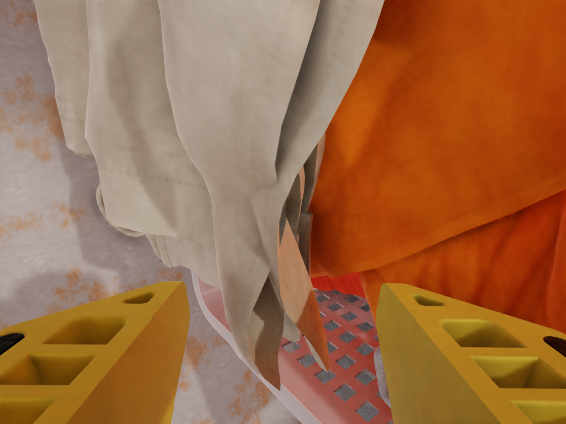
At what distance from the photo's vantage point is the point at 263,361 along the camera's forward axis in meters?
0.118

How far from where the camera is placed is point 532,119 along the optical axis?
8.9cm

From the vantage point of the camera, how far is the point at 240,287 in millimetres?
104

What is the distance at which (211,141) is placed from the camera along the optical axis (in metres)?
0.092

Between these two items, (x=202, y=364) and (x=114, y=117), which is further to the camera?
(x=202, y=364)

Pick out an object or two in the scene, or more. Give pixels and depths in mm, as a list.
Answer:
- beige shorts (143, 79): 134 mm

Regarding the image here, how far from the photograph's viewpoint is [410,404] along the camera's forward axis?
7.8 cm

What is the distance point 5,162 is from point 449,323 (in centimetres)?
30.1

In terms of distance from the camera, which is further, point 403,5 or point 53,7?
point 53,7

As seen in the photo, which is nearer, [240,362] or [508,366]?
[508,366]

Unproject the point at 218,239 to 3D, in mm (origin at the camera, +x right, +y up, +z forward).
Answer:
(-19, -8, 114)

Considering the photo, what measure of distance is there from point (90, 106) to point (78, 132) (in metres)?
0.102

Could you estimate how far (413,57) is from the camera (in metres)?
0.105

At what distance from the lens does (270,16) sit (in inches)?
2.84

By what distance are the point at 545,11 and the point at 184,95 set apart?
79mm

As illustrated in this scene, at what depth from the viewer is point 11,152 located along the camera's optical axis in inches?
10.64

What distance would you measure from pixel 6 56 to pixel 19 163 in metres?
0.073

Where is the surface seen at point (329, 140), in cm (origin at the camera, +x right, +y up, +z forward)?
(1.5, 2.2, 12.1)
